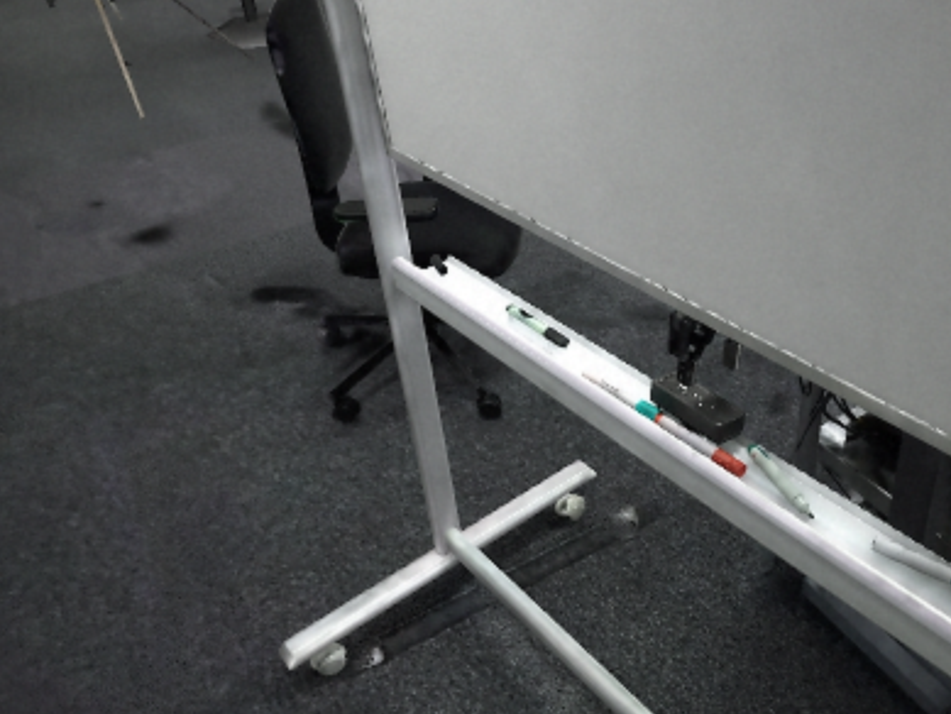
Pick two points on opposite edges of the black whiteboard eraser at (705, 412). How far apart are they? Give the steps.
True size ≈ 13.4 cm
Endpoints: (652, 379), (740, 434)
Size in pixels = √((740 − 652)² + (434 − 379)²) = 104 px
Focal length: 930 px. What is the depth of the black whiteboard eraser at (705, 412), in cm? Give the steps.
Distance = focal length × true size ÷ size in pixels = 930 × 13.4 ÷ 104 = 119.8 cm
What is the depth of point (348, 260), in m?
2.253
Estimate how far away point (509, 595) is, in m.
1.735
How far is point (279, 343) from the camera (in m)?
2.760
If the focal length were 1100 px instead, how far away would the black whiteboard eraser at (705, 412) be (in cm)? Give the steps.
Distance = focal length × true size ÷ size in pixels = 1100 × 13.4 ÷ 104 = 141.7 cm
